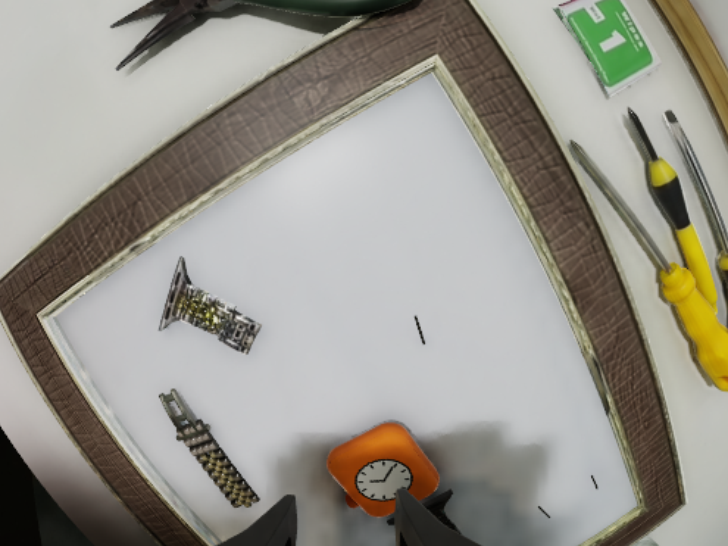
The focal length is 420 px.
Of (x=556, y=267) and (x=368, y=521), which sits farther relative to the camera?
(x=368, y=521)

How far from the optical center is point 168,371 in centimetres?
15.8

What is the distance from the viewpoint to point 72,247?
5.64 inches

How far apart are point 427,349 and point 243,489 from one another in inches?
4.06

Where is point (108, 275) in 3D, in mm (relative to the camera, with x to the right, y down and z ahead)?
(-103, 4, 149)

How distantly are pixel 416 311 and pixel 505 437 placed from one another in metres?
0.072

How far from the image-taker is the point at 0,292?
0.147 meters

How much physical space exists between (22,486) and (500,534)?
65.19 inches

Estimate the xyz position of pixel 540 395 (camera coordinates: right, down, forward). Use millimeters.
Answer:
(74, 53, 162)

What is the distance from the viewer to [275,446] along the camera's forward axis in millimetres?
164

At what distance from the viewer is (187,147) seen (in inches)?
5.40

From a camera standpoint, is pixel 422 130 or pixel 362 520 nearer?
pixel 422 130

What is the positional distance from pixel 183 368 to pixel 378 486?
91 millimetres

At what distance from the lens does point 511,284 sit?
15.3 cm

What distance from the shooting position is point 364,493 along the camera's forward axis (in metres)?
0.155

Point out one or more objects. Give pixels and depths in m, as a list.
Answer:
- watch band [211,308]: 0.150 m
- yellow screwdriver [708,346]: 0.152 m
- green handled pliers [305,2]: 0.122 m
- green wipe packet [611,33]: 0.139 m
- orange watch [394,467]: 0.153 m

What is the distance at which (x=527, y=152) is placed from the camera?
0.456 feet
